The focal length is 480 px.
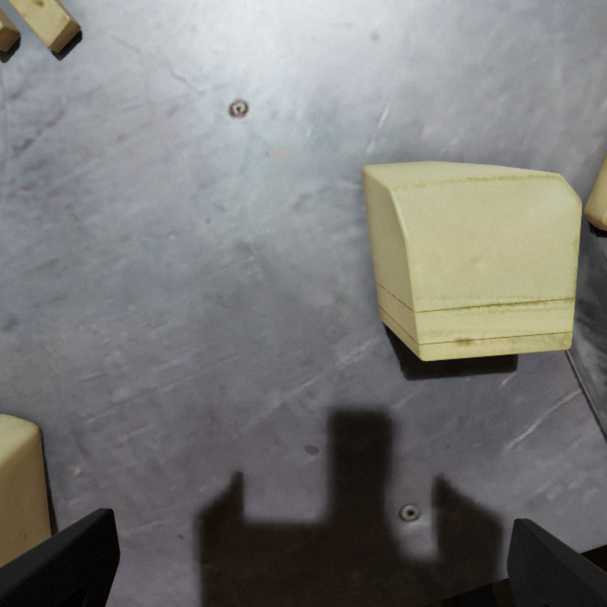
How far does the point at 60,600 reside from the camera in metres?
0.084

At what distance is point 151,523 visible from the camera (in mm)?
248

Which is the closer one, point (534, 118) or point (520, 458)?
point (534, 118)

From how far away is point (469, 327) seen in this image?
0.507 feet

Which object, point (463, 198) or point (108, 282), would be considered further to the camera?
point (108, 282)

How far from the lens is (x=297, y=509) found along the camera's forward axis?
244 millimetres

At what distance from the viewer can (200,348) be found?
0.224 meters

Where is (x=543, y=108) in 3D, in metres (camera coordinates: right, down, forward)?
(0.097, -0.079, 0.194)

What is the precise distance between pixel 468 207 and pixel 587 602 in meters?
0.108

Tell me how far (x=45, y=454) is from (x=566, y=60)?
291mm

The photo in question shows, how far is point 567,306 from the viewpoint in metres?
0.152

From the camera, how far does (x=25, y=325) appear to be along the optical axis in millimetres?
223

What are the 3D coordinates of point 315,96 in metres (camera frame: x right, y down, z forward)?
(0.005, -0.084, 0.195)

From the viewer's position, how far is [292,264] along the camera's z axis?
21.3 cm

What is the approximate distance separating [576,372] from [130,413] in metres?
0.209

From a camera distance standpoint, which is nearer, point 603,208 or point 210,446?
point 603,208

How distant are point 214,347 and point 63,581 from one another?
142 mm
